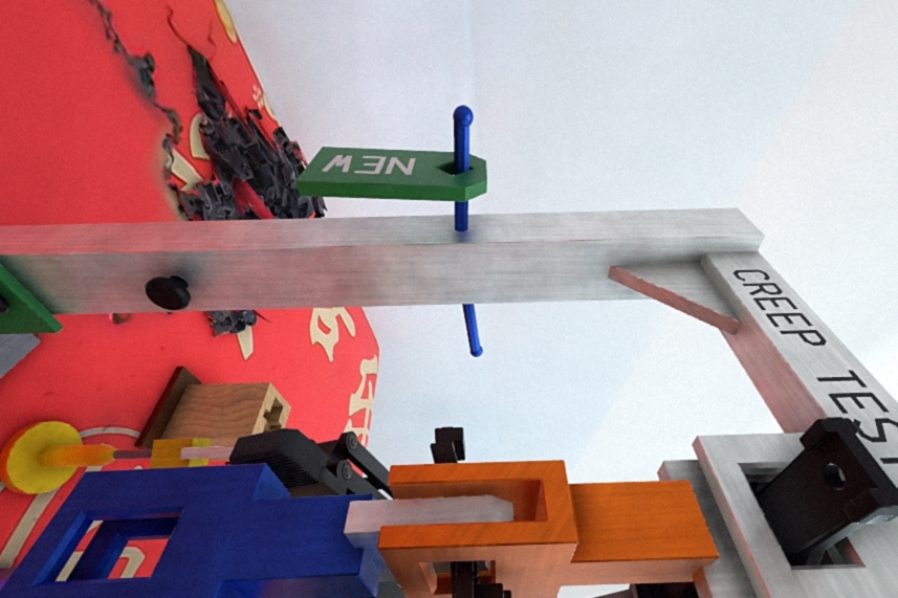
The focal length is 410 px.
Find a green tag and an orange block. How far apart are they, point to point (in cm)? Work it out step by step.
Green tag: at (356, 162), depth ≈ 13.6 cm
Orange block: at (538, 556), depth ≈ 7.3 cm
Difference in the image plane ≈ 11.2 cm
Depth difference = 13.6 - 7.3 = 6.3 cm
Distance = √(difference in the image plane² + depth difference²) = √(11.2² + 6.3²) = 12.9 cm
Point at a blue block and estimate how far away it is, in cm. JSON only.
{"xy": [217, 546], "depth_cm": 7.9}
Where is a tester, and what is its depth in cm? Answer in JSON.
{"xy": [676, 261], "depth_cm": 15.2}
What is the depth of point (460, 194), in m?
0.128
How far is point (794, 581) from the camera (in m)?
0.072
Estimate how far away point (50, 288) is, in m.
0.154
